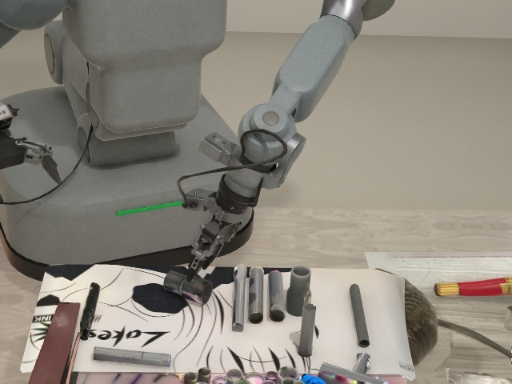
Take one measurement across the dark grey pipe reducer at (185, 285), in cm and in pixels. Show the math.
Physical size ≈ 8.7 cm
Edge pixels: (164, 279), (211, 294)
Apparent size = √((211 − 164)² + (294 − 279)²) = 49 px
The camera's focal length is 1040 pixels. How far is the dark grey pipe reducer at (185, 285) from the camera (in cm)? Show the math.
Distance = focal length × physical size ÷ apparent size = 1040 × 8.7 ÷ 49 = 184.7 cm
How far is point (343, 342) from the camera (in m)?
1.745
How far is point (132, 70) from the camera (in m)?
2.014
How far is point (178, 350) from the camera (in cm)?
170.5
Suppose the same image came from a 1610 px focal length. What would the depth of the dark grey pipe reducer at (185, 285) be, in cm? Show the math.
Distance = focal length × physical size ÷ apparent size = 1610 × 8.7 ÷ 49 = 285.9 cm
